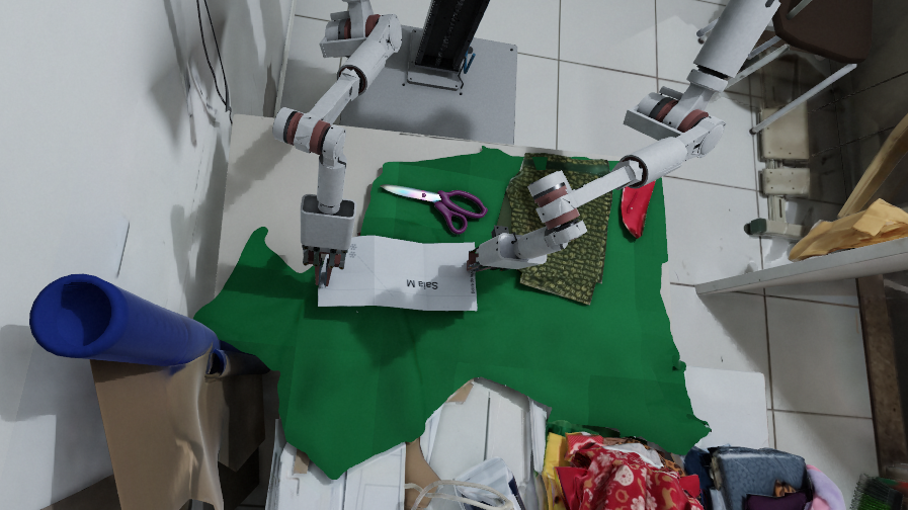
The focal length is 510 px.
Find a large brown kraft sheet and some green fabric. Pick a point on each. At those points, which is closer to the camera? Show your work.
Large brown kraft sheet: pixel (166, 443), depth: about 63.9 cm
Green fabric: pixel (518, 329), depth: about 104.0 cm
Depths: 63.9 < 104.0
Closer: large brown kraft sheet
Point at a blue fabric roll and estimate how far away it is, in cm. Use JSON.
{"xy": [66, 302], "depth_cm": 44.4}
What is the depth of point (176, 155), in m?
0.862
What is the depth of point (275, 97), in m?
1.889
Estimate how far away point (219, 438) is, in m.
1.023
